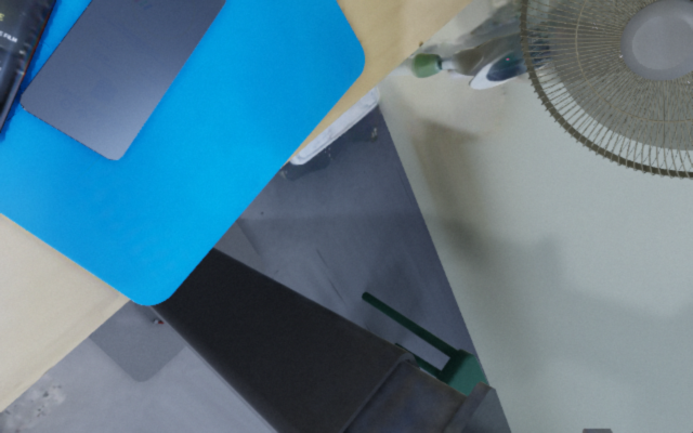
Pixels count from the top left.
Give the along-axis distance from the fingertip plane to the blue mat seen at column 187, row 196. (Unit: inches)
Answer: 9.7 inches
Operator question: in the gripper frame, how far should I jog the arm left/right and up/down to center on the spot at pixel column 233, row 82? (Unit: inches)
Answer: left by 3.1 inches / down by 0.8 inches
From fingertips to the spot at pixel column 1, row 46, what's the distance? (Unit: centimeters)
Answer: 27.9 centimeters
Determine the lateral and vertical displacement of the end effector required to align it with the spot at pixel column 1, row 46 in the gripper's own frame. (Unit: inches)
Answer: left by 7.3 inches / up by 1.0 inches
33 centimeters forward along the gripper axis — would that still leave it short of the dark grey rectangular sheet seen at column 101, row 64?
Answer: no
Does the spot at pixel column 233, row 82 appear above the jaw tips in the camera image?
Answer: yes
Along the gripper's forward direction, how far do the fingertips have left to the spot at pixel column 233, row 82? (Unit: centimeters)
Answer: 29.9 centimeters
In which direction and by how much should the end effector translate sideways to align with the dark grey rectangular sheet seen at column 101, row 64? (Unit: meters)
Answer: left by 0.148 meters
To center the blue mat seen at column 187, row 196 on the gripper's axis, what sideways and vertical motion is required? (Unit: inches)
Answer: left by 4.4 inches / down by 3.7 inches
